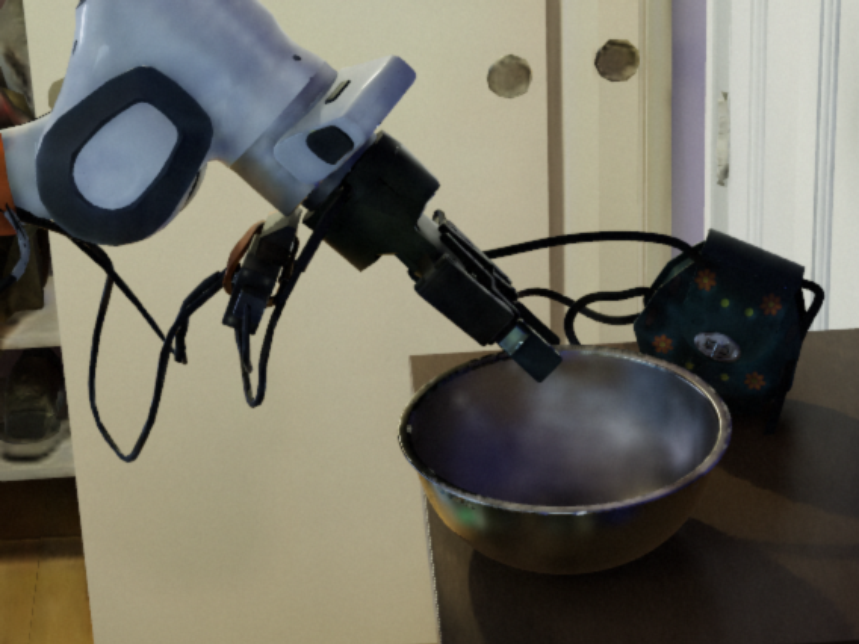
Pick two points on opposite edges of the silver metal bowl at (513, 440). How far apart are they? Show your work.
Actual size ~ 18.0 cm
Opposite edges: (407, 459), (719, 459)
Apparent size = 719 - 407 = 312 px
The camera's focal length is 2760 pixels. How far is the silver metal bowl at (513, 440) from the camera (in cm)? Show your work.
Distance = focal length * actual size / apparent size = 2760 * 18.0 / 312 = 159.2 cm
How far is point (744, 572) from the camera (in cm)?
162.3
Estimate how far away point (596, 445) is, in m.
1.715
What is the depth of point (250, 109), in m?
1.633
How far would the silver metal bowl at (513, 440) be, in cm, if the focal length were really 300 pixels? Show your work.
Distance = focal length * actual size / apparent size = 300 * 18.0 / 312 = 17.3 cm
